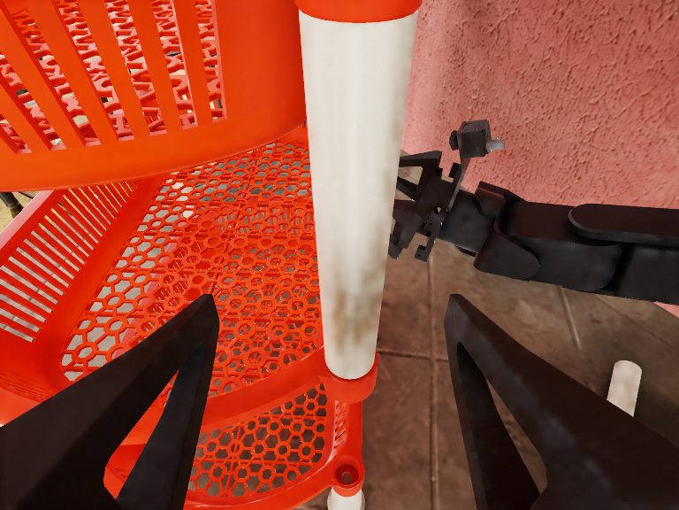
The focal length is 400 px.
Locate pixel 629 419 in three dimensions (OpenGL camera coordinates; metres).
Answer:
(0.050, -0.028, -0.068)

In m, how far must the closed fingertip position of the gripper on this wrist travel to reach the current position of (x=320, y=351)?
0.059

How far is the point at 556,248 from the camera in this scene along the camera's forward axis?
367 millimetres

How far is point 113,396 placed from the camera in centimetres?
7.5

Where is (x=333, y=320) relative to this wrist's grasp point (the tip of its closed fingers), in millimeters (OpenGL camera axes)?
(0, -6, -15)

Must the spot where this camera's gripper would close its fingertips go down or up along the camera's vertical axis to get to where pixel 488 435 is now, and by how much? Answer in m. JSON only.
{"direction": "down", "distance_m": 0.031}

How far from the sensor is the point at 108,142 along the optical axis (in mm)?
93

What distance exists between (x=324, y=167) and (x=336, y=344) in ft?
0.258

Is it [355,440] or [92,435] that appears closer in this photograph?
[92,435]

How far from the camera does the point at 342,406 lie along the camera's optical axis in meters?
0.348

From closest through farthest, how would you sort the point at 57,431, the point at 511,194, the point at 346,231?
the point at 57,431 < the point at 346,231 < the point at 511,194

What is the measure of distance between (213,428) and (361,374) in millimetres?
63

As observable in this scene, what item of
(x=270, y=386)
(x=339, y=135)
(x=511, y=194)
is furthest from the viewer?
(x=511, y=194)

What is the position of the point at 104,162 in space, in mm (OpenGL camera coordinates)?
(-57, 23, -98)

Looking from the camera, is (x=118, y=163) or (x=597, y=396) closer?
(x=597, y=396)

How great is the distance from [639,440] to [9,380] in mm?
238

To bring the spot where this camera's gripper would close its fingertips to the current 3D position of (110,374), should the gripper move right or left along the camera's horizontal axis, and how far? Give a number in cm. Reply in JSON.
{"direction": "left", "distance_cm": 4.4}

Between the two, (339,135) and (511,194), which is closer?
(339,135)

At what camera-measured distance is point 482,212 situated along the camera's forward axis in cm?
39.0

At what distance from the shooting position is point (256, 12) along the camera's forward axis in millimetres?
85

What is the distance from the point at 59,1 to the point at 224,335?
0.315 metres

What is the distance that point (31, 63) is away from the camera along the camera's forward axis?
75 mm

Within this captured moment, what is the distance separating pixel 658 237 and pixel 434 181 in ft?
0.634

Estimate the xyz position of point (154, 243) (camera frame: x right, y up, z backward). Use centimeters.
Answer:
(-14.6, 0.9, -31.4)

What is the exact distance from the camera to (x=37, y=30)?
0.627 feet

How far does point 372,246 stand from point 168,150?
0.060m

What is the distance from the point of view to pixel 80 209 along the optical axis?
0.285m
